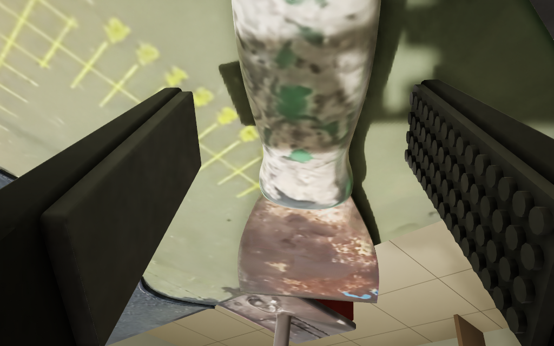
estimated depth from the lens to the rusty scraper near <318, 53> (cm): 8.8
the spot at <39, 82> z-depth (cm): 13.4
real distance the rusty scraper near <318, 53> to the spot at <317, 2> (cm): 1.2
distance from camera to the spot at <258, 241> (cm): 17.7
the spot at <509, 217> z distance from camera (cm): 5.5
